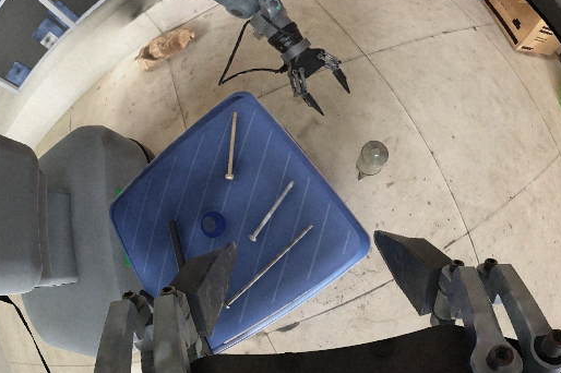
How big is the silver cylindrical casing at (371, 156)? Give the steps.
Physical size ~ 5.6 cm
Opposite edges: (361, 148), (383, 166)
Apparent size = sqrt((383 - 361)**2 + (166 - 148)**2) = 28 px
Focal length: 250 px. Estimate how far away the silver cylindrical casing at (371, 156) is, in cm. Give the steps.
Distance = focal length * physical size / apparent size = 250 * 5.6 / 28 = 50.0 cm
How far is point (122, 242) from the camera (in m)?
0.25
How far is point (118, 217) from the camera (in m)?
0.24
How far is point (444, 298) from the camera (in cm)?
6.2
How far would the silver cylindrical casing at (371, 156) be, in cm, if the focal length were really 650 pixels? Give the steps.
Distance = focal length * physical size / apparent size = 650 * 5.6 / 28 = 130.0 cm
